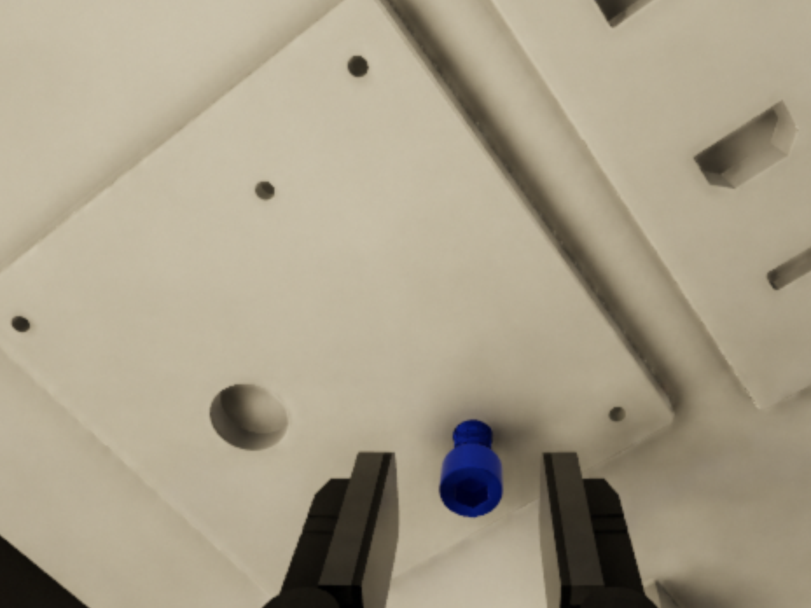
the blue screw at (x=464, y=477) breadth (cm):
1.3
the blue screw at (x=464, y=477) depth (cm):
15.2
